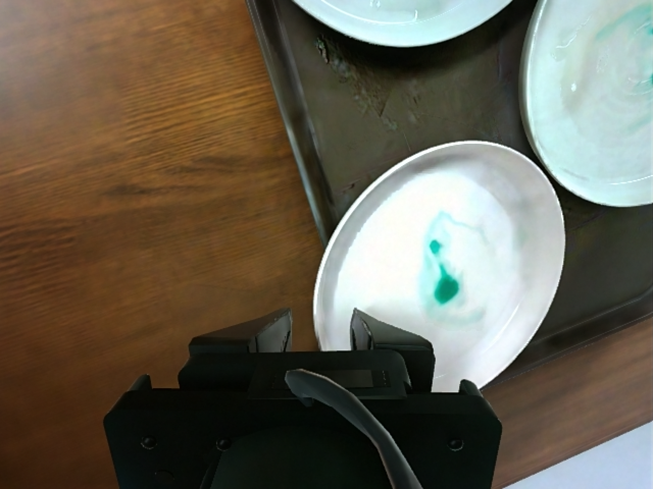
**I need to know if point (112, 398) is closer than 16 cm to the camera.**
No

**i need the depth for point (74, 39)
In centimeters, please. Number only.**
15.2

**Point (307, 463) is how far from the camera, in centimeters? Number only.**
7.3

